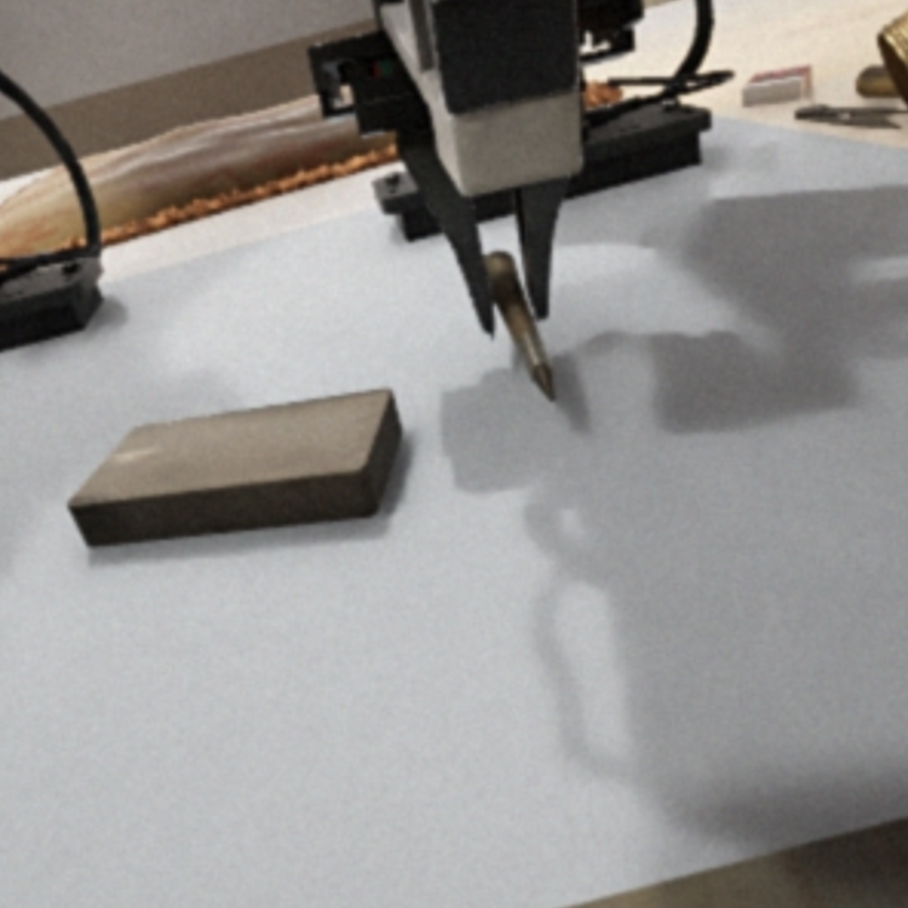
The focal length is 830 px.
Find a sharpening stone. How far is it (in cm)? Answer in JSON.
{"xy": [213, 461], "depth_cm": 26.0}
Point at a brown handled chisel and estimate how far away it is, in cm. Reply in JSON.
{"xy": [516, 320], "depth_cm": 28.2}
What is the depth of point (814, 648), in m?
0.164
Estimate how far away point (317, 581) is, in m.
0.222
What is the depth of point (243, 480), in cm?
24.5
